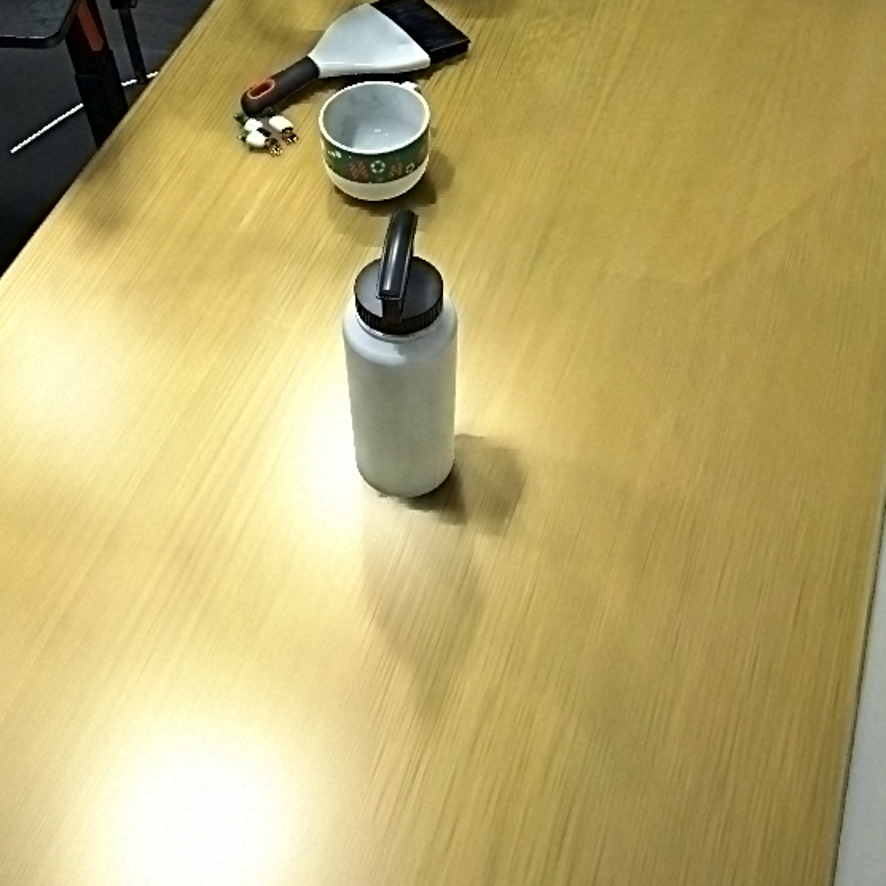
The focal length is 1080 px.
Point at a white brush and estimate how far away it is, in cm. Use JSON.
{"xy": [351, 47], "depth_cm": 133.3}
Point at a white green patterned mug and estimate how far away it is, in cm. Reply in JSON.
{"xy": [346, 126], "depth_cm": 123.3}
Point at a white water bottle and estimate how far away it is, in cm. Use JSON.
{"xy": [397, 419], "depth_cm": 88.2}
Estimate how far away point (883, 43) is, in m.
1.294
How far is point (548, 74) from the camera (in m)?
1.319
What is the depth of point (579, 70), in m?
1.317
